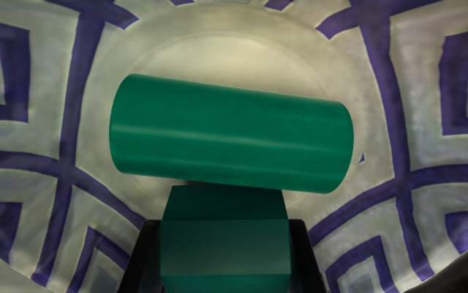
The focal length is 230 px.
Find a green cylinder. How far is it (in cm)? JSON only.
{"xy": [184, 120], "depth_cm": 5.5}
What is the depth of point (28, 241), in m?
0.073
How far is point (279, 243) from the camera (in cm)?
7.2
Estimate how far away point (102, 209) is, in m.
0.095
